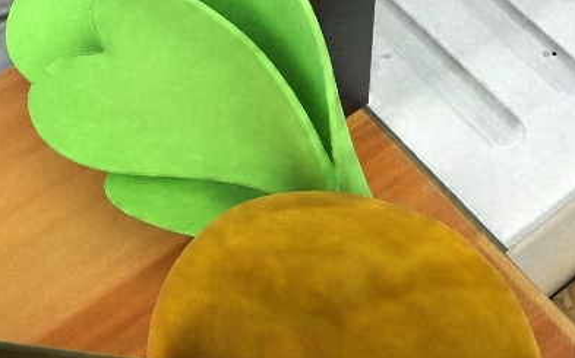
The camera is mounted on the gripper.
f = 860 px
* **distance camera to the surface at (2,307):** 14.1cm
* **distance camera to the surface at (63,252):** 14.5cm
* **distance camera to the yellow toy vegetable at (325,354):** 7.1cm
* **distance camera to the surface at (12,75):** 16.3cm
* **distance camera to the surface at (420,292):** 7.5cm
* **distance camera to the surface at (505,177):** 15.2cm
